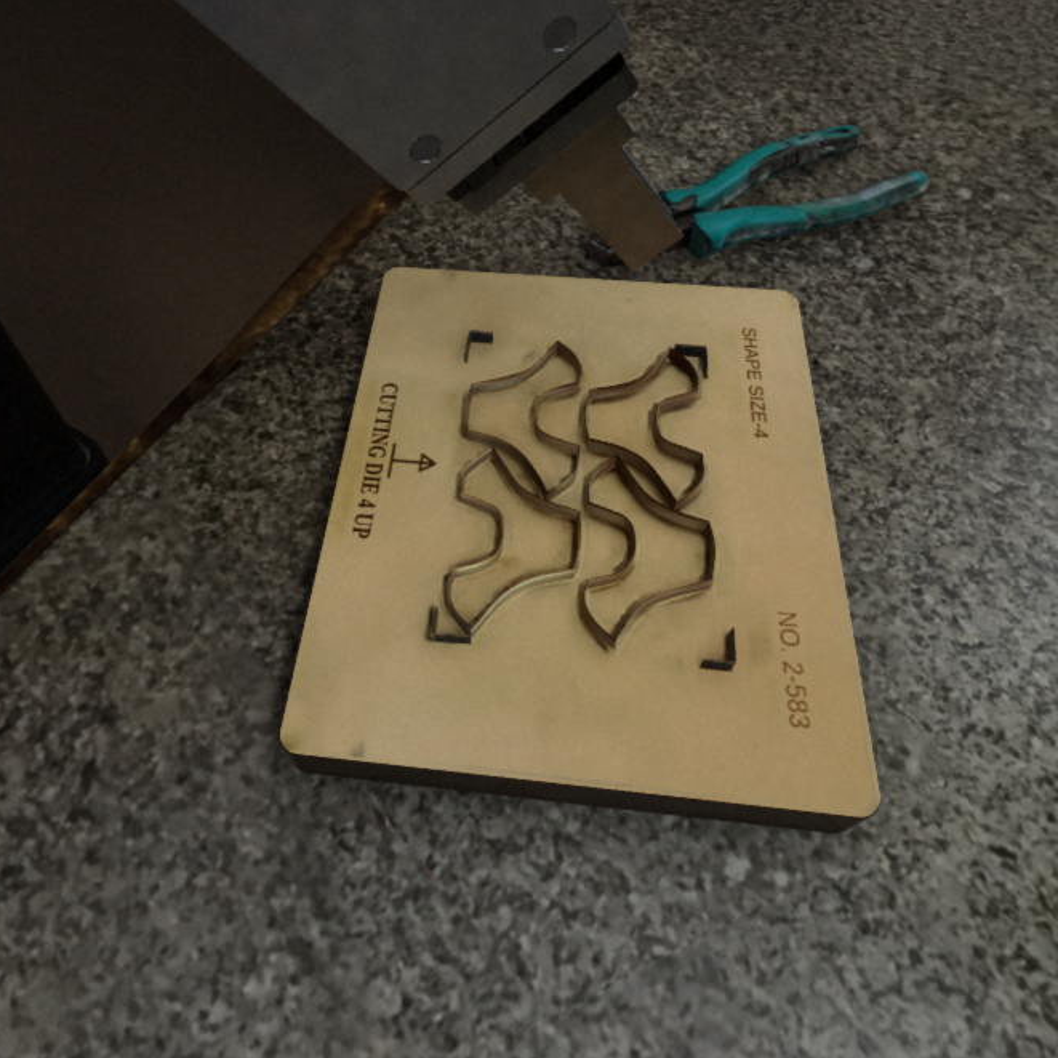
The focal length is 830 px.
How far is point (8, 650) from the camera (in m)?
0.281
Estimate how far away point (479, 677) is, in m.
0.251
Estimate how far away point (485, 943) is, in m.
0.229
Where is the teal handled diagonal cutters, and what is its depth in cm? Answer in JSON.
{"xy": [701, 218], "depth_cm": 37.4}
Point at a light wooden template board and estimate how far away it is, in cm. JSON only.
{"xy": [645, 570], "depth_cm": 26.9}
